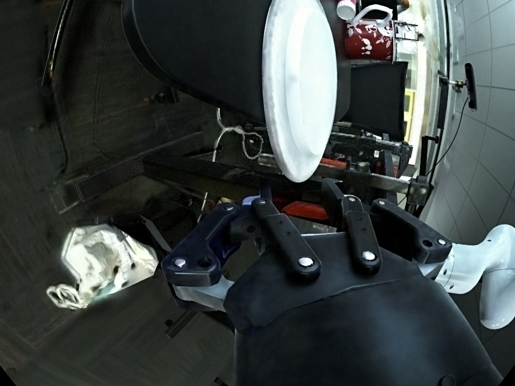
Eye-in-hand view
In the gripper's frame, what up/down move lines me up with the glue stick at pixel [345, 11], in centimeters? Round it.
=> 22 cm up
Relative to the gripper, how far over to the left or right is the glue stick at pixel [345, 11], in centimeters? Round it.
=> 11 cm to the right
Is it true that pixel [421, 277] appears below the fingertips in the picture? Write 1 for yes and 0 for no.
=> 1
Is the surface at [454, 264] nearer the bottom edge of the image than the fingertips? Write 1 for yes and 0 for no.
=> 1
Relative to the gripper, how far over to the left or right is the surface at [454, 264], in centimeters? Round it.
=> 36 cm to the right
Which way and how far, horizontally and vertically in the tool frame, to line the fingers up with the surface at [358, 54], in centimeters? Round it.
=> 16 cm to the right, then 17 cm up
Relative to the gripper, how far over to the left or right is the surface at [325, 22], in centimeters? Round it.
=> 3 cm to the right
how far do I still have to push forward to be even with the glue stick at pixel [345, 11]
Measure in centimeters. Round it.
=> ~17 cm
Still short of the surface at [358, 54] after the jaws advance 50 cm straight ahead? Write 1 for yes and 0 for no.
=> 0
